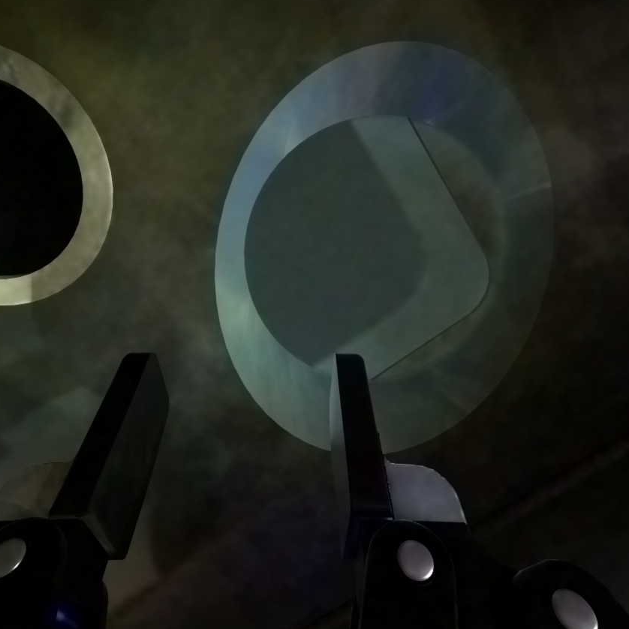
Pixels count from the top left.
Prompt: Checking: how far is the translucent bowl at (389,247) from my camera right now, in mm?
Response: The translucent bowl at (389,247) sits about 168 mm away.

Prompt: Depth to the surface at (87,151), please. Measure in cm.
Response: Approximately 14.3 cm.

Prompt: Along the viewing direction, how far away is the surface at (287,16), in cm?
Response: Close to 13.9 cm.

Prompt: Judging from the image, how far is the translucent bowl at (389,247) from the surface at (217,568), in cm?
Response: Roughly 19.1 cm in a straight line.

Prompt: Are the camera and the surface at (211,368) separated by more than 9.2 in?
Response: No.

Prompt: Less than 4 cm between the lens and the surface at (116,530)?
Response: No.

